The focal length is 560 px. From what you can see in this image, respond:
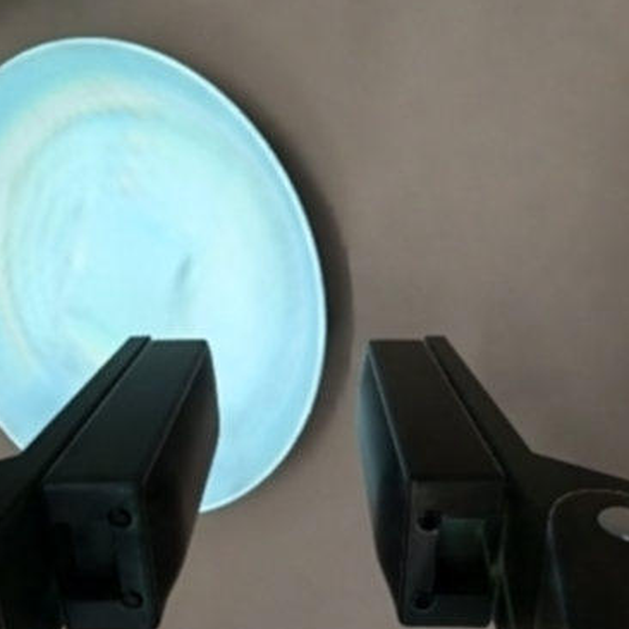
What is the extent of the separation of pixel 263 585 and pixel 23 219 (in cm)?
19.2

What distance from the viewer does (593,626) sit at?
0.123 feet

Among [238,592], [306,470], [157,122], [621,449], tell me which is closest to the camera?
[621,449]

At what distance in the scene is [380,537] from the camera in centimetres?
6.7

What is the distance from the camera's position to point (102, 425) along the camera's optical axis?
0.229 feet

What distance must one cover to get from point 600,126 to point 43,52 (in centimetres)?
18.3

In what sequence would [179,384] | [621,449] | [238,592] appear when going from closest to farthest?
[179,384] → [621,449] → [238,592]

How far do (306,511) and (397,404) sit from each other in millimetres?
168

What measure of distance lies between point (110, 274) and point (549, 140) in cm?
17.2

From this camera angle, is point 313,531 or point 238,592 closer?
point 313,531

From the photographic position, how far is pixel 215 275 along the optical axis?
0.700ft

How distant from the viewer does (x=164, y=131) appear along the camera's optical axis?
204mm

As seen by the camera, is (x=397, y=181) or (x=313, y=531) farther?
(x=313, y=531)

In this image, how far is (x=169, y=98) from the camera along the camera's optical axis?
196 millimetres

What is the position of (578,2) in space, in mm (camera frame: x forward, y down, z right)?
(151, -85, 71)

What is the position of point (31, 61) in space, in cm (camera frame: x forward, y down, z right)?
(19.6, -9.1, -10.2)

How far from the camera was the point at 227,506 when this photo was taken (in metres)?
0.245

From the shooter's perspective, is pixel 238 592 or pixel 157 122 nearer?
pixel 157 122

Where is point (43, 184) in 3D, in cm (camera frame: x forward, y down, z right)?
(23.2, -5.5, -11.4)

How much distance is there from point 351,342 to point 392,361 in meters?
0.111

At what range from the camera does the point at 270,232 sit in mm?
199

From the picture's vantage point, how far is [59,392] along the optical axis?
26.0 centimetres

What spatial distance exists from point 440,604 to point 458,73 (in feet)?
0.489
